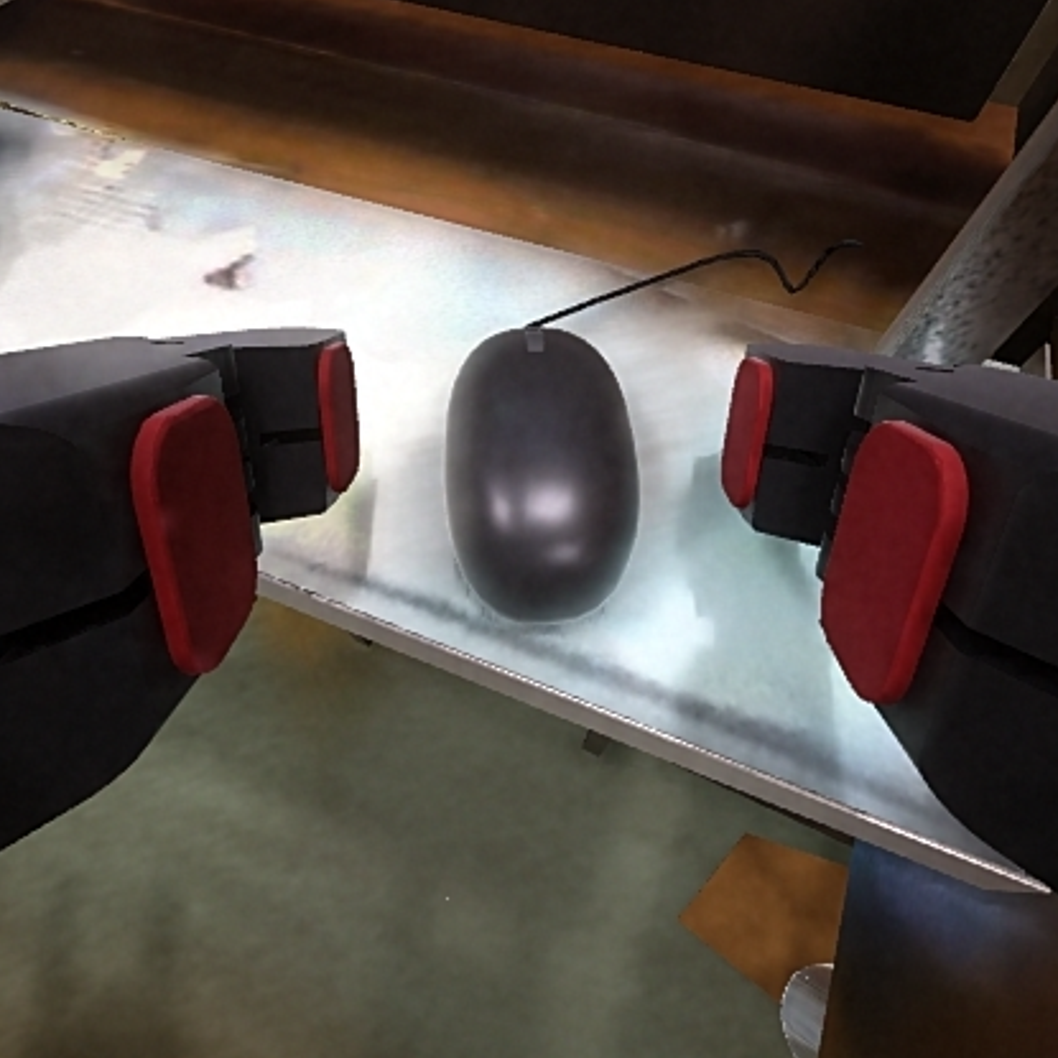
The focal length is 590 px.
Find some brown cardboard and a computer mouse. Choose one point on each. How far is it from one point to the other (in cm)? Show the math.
Brown cardboard: pixel (776, 898), depth ≈ 95.9 cm
Computer mouse: pixel (551, 393), depth ≈ 16.9 cm
Gap across the image ≈ 75.4 cm
Depth gap = 95.9 - 16.9 = 79.0 cm
Distance = √(gap across the image² + depth gap²) = √(75.4² + 79.0²) = 109.2 cm
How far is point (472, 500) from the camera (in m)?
0.156
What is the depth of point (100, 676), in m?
0.062
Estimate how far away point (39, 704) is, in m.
0.058
